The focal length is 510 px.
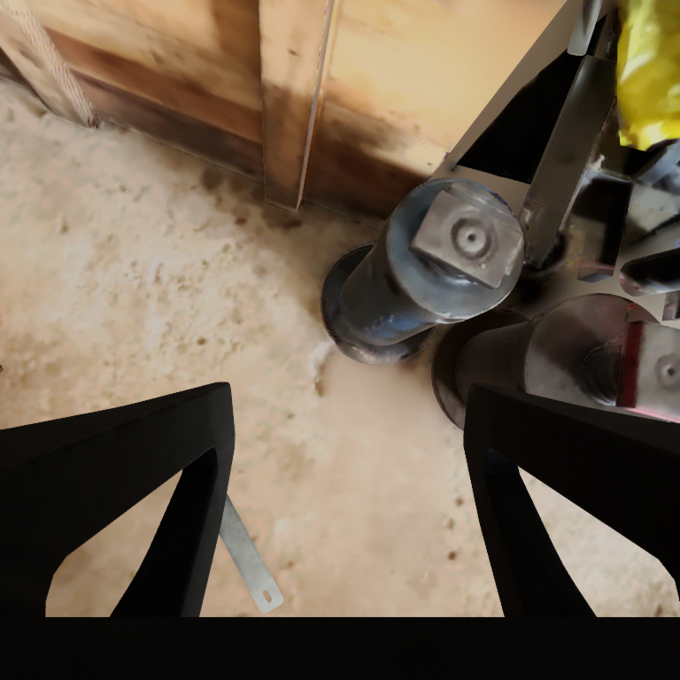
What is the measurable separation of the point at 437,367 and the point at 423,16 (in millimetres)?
390

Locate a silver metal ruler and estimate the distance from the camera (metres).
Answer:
(243, 550), 0.566 metres

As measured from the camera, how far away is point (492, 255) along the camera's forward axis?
351 mm

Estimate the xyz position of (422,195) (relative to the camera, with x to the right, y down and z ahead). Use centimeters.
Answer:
(6.5, -11.4, 40.2)

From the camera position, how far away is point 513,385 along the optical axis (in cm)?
40.3

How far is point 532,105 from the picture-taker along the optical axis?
2.049ft

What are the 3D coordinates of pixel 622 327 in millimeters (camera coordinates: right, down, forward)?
(217, -10, 393)

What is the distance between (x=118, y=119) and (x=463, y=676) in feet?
2.178

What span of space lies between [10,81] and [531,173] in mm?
611

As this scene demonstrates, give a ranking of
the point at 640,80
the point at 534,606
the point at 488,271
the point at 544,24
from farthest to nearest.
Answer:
the point at 640,80 → the point at 488,271 → the point at 544,24 → the point at 534,606

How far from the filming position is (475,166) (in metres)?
0.616

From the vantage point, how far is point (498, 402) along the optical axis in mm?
82

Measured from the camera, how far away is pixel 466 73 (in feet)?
1.037

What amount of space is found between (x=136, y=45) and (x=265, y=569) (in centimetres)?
52.3

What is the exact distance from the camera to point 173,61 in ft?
1.374

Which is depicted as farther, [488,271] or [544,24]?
[488,271]

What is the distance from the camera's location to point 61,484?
43 mm

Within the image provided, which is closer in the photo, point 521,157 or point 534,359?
point 534,359
